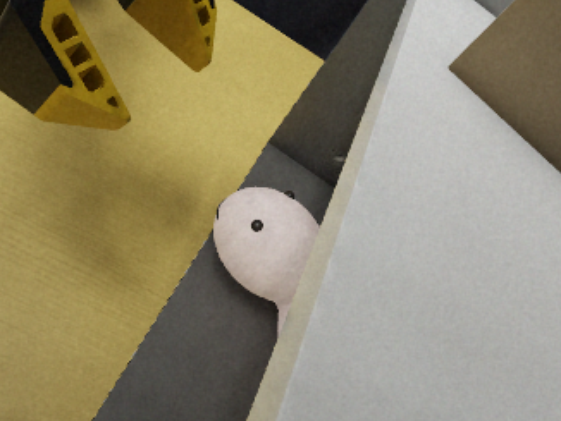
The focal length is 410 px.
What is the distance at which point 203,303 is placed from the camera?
28.5cm

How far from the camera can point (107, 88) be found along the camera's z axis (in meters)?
0.19

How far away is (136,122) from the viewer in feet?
1.67

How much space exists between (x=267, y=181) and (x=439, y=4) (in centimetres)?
19.9

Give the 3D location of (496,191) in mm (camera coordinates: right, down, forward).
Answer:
(75, -7, 145)

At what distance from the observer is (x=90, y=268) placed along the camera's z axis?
39.3 cm

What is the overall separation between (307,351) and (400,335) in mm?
24

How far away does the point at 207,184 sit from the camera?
1.683ft

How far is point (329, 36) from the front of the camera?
1382mm

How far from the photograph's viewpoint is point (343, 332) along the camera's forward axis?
0.08 m

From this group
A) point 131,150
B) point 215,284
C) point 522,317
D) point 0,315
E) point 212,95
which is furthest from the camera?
point 212,95

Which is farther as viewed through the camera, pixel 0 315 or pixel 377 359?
pixel 0 315

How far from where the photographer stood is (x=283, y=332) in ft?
0.30

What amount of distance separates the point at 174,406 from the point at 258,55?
23.99 inches

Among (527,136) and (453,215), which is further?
(527,136)

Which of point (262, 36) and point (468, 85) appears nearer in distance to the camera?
point (468, 85)

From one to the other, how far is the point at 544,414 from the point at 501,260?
4.2 centimetres

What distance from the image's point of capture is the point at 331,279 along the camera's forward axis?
0.291 ft

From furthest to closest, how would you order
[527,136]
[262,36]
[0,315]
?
[262,36] → [0,315] → [527,136]

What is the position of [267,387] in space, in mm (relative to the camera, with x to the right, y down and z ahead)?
(-3, 34, 79)

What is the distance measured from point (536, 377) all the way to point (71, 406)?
0.35m

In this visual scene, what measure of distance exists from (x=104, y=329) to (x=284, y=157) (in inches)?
9.17

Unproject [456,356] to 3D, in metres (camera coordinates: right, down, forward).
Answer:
(0.040, 0.033, 0.095)
